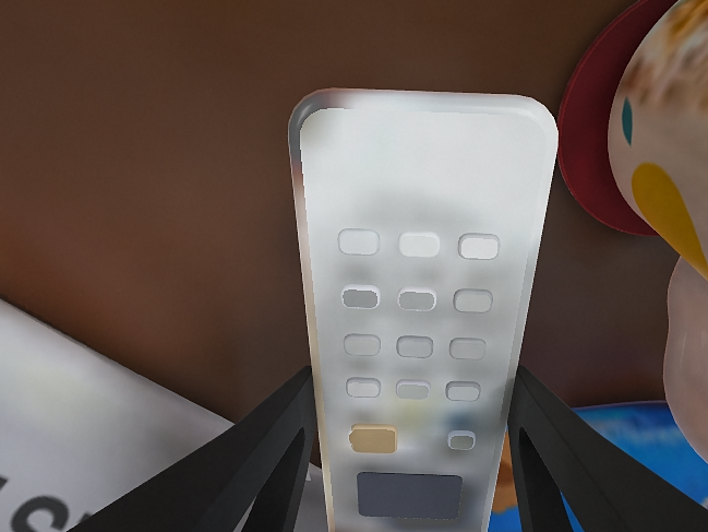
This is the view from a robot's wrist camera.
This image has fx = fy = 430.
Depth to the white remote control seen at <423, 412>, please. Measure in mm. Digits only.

108

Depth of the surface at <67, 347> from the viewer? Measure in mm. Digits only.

218

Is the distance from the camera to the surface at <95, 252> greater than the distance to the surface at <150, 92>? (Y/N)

Y

